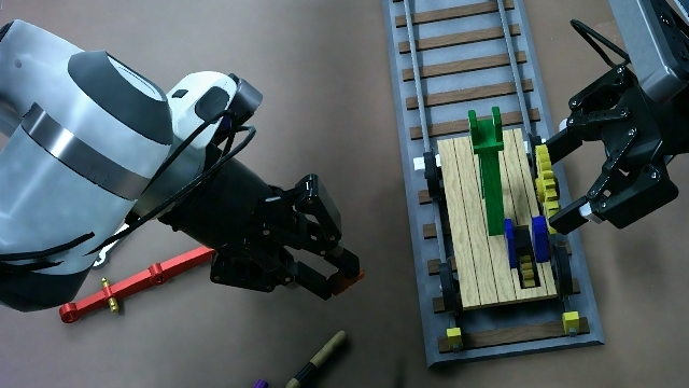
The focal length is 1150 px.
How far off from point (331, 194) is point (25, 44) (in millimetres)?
459

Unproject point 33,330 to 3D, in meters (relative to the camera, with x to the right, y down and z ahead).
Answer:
(-0.314, 0.138, 1.159)

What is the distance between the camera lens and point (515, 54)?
4.174ft

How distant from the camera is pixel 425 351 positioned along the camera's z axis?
1.070 metres

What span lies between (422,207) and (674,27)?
1.249 feet

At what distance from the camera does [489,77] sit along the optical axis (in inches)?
49.71

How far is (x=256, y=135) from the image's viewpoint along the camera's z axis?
1.278 meters

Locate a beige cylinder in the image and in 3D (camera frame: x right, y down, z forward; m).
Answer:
(313,365), at (-0.029, 0.160, 1.070)

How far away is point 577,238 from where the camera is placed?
1.118m

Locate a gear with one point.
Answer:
[549,185]

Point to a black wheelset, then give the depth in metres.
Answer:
(432,178), 1.119 metres

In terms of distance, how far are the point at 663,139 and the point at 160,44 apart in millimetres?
705

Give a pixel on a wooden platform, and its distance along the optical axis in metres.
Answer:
[478, 233], 1.072 metres

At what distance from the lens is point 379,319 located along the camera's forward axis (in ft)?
3.616

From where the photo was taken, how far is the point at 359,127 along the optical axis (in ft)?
4.136

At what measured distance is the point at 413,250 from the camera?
1143 millimetres

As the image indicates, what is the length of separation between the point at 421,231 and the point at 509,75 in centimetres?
22.6

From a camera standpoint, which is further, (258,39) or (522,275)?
(258,39)

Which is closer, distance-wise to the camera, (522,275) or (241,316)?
(522,275)

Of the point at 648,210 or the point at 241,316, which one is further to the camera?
the point at 241,316

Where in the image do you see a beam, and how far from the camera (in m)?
[157,278], 1.166 m

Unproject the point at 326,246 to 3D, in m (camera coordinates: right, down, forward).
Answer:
(-0.015, 0.044, 0.977)
